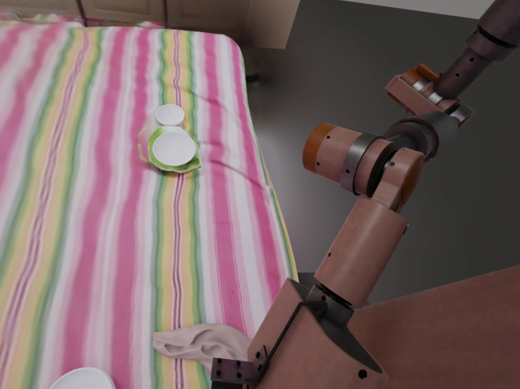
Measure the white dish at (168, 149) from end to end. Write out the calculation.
Actual size ≈ 7.7 cm
Edges: (152, 148), (195, 148)
Apparent size = 195 − 152 = 43 px
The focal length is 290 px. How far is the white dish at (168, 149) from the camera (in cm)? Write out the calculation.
Distance = focal length × actual size / apparent size = 290 × 7.7 / 43 = 51.9 cm
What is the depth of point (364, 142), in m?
0.249
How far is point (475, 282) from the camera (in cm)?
31.7
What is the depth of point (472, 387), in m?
0.273
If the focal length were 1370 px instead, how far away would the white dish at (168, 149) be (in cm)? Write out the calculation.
Distance = focal length × actual size / apparent size = 1370 × 7.7 / 43 = 245.3 cm
